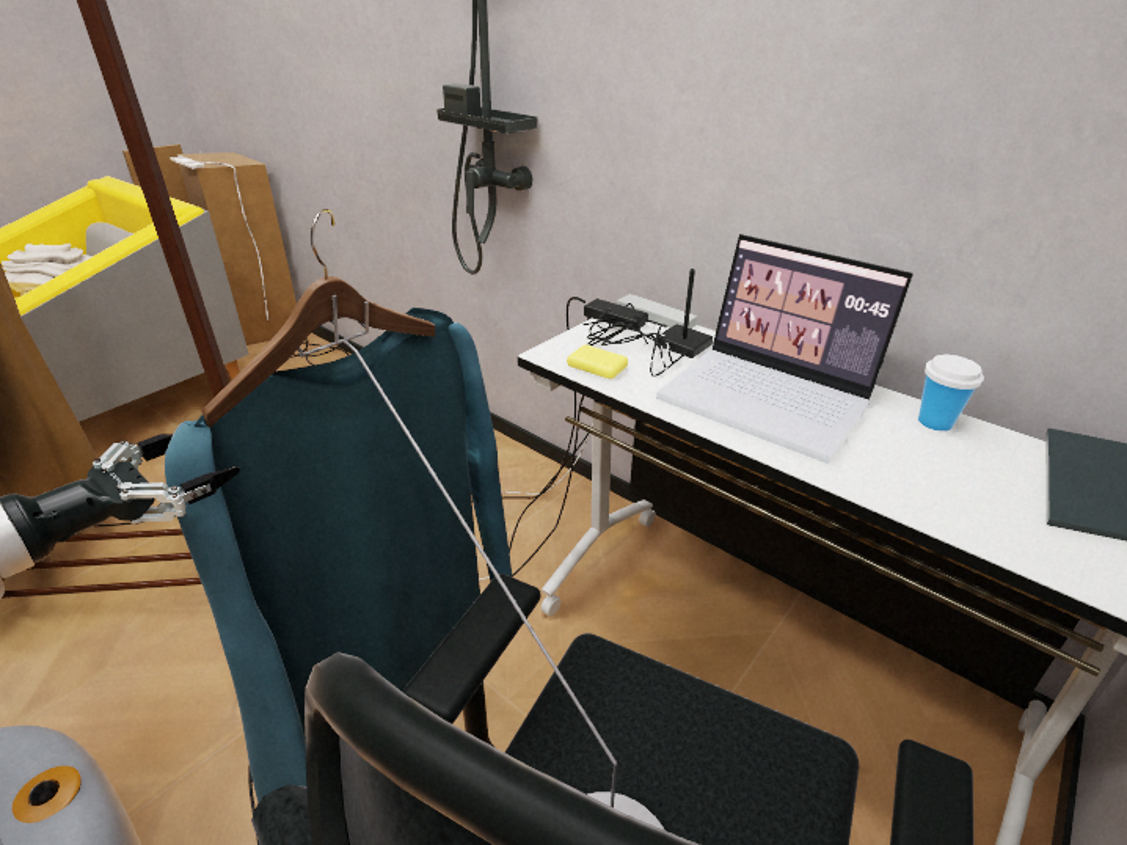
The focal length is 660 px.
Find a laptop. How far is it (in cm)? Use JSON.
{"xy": [768, 313], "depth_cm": 133.7}
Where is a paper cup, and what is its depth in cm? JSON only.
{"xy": [942, 399], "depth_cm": 117.0}
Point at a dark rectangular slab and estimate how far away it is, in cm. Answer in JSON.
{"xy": [1091, 486], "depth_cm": 106.3}
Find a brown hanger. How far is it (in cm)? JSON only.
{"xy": [306, 310], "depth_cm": 75.4}
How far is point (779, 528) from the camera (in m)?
1.611
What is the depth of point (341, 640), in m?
1.005
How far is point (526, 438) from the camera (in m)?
2.407
